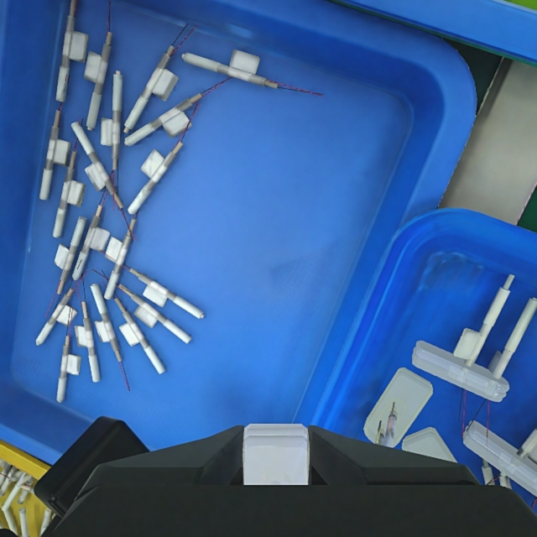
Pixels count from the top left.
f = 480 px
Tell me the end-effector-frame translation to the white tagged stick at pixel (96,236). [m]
0.114 metres left; 0.054 metres up; 0.167 metres forward
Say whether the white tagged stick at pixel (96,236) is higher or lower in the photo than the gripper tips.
higher
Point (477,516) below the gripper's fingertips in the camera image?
yes
